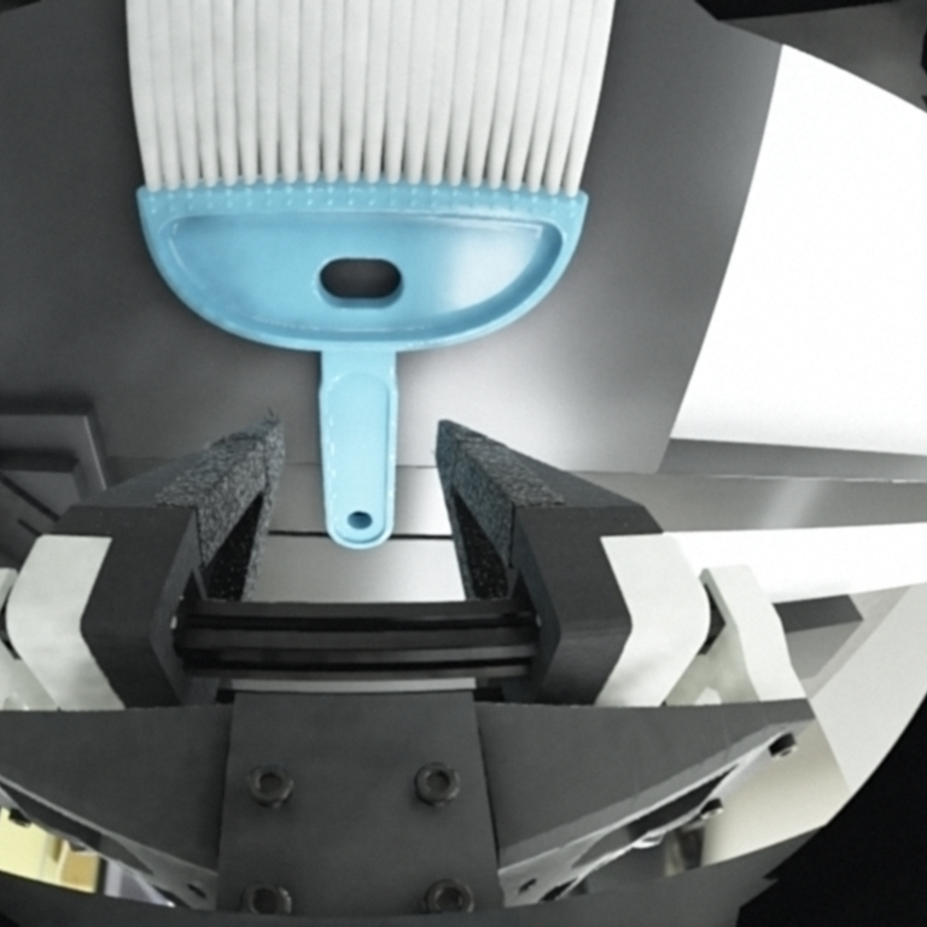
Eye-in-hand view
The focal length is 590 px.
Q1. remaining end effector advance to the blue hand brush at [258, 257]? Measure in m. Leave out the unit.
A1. 0.023

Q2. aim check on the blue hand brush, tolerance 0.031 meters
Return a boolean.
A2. false

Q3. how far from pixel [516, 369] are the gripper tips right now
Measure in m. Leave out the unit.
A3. 0.061

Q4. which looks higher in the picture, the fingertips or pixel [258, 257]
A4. pixel [258, 257]

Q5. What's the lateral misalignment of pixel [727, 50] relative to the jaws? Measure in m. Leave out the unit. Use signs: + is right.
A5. 0.111

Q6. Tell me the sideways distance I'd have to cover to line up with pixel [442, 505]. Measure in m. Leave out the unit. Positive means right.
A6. 0.028

